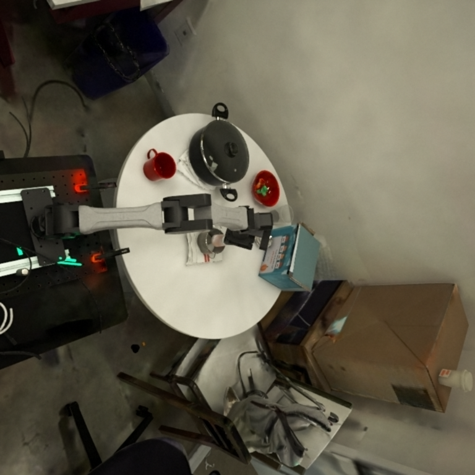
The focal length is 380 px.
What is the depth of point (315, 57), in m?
1.642
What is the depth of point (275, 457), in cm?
152.9
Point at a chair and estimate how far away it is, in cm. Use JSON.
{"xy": [215, 429], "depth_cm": 153.2}
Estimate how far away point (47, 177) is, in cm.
104.6
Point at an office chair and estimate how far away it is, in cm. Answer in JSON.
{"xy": [168, 449], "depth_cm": 159.3}
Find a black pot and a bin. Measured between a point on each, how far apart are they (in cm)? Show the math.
Black pot: at (201, 169), depth ≈ 142.5 cm
Bin: at (100, 53), depth ≈ 170.8 cm
Difference in the image plane ≈ 74.1 cm
Depth difference = 170.8 − 142.5 = 28.3 cm
Distance = √(difference in the image plane² + depth difference²) = √(74.1² + 28.3²) = 79.3 cm
